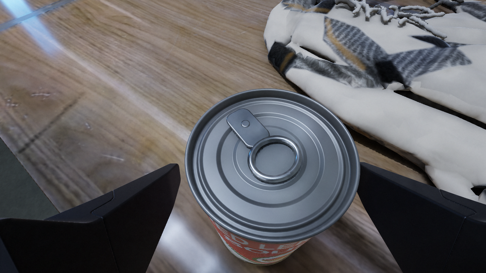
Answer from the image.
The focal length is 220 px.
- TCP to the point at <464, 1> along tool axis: 0.27 m.
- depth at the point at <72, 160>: 0.20 m.
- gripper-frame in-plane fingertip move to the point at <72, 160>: Left: 0.17 m, then down: 0.04 m.
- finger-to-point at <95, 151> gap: 0.18 m.
